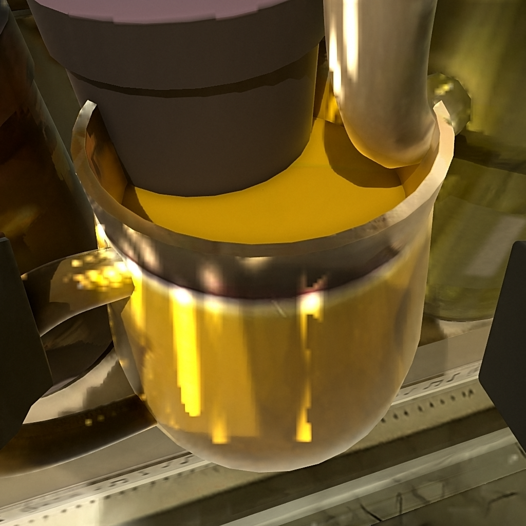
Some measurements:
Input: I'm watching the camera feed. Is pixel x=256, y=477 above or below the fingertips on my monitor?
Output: below
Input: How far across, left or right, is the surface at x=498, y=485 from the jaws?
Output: right 12.6 cm
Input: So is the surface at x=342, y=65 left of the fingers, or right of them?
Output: right
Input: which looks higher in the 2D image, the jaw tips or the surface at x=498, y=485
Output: the jaw tips
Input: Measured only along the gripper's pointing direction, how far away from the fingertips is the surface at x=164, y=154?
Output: 3.3 cm
